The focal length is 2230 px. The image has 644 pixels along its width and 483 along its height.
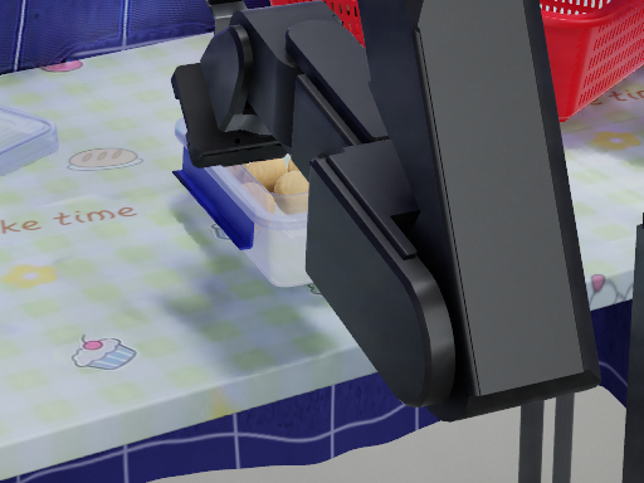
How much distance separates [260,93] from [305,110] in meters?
0.076

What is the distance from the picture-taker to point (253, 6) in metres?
2.081

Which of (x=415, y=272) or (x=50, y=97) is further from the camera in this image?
(x=50, y=97)

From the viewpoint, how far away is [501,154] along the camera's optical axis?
117.0 centimetres

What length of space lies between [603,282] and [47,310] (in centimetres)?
39.5

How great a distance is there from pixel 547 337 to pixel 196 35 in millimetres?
937

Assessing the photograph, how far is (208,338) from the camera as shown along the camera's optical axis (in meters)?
1.509

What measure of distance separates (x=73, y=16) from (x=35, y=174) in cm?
25.8

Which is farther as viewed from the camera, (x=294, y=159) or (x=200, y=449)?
(x=200, y=449)

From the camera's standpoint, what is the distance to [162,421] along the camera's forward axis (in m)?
1.440

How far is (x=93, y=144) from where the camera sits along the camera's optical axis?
182.2 cm

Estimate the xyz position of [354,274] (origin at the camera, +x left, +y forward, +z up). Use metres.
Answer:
(-0.018, 1.241, -0.019)

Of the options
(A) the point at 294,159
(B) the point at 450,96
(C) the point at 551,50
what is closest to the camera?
(B) the point at 450,96

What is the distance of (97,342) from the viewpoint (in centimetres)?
150.5

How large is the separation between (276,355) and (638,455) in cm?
25.4

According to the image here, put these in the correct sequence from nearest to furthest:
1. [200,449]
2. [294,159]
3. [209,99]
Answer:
[294,159] → [209,99] → [200,449]

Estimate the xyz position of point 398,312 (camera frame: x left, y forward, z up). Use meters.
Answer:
(-0.041, 1.191, -0.038)

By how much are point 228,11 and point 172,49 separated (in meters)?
0.476

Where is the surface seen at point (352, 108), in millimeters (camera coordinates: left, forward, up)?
(-18, 1321, 79)

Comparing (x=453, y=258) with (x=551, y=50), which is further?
(x=551, y=50)

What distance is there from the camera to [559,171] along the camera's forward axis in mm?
1194

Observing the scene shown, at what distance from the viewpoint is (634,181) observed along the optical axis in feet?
5.723

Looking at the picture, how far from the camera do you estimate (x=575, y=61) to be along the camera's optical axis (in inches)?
71.24
